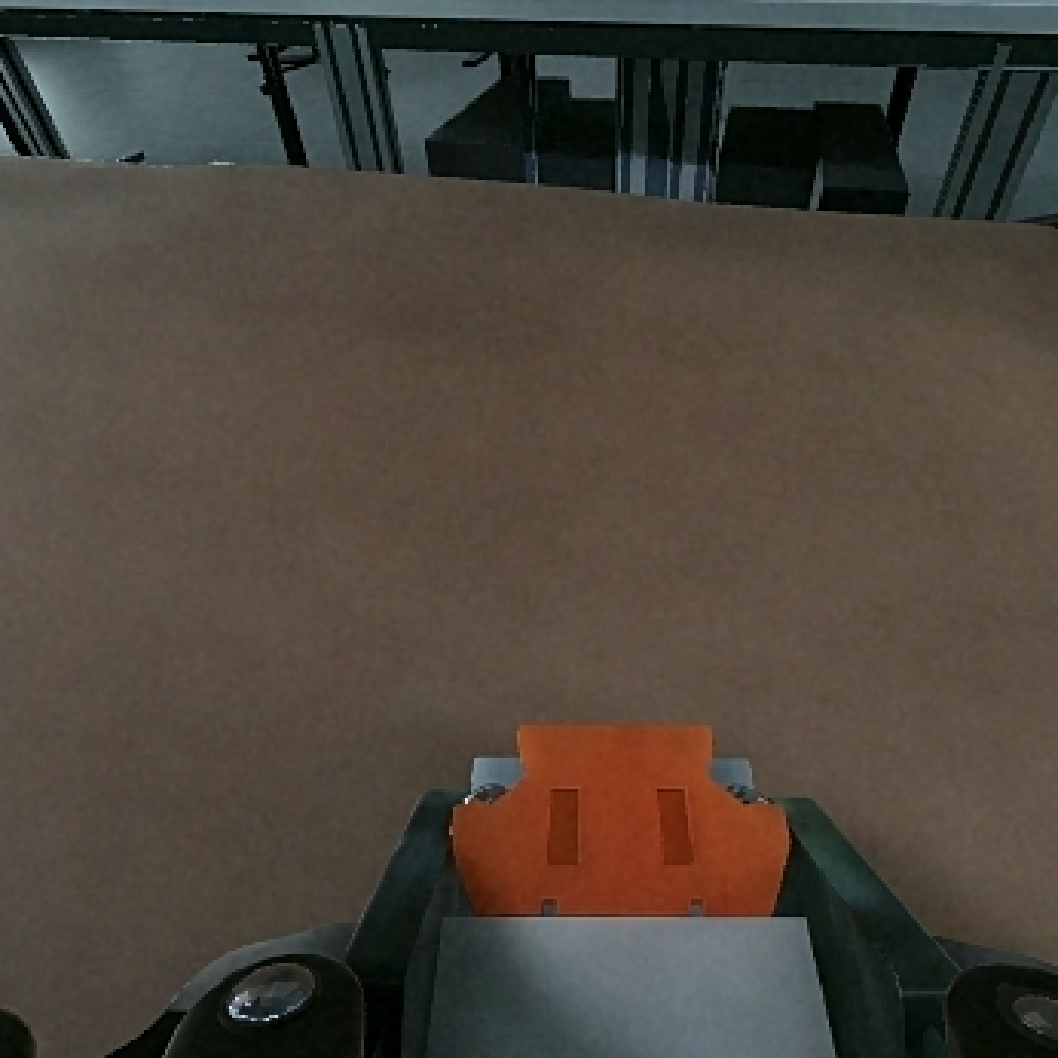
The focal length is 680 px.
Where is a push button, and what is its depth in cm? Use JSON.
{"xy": [588, 885], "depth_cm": 7.1}
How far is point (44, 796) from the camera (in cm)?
13.6
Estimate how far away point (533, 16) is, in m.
0.882
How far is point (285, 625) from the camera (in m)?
0.165
